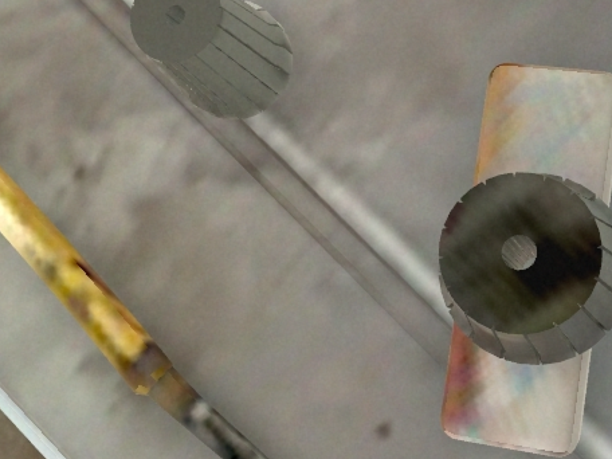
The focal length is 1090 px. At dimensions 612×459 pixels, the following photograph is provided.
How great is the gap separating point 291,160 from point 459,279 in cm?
10.6

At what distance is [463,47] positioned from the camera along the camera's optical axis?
303 millimetres

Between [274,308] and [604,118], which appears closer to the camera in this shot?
[604,118]

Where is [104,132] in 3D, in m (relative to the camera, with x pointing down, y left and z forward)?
(-0.029, 0.061, 0.331)

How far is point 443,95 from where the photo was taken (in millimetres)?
304

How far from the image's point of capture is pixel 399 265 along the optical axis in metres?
0.30

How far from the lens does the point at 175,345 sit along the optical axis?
317mm

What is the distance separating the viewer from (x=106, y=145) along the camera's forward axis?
33.1 cm

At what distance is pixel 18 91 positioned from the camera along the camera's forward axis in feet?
1.12

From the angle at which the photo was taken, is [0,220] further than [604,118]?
Yes

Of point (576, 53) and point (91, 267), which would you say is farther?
point (91, 267)

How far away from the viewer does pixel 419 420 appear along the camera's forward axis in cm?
29.5

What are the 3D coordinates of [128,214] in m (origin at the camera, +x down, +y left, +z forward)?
(-0.005, 0.053, 0.326)

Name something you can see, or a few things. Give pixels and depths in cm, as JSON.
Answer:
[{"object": "ribbed tapered cylinder", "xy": [495, 287], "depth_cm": 21.6}]

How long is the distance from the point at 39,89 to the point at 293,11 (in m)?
0.08

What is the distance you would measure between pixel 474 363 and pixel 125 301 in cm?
11.1

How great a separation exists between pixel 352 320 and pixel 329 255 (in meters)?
0.02

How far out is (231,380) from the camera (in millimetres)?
311
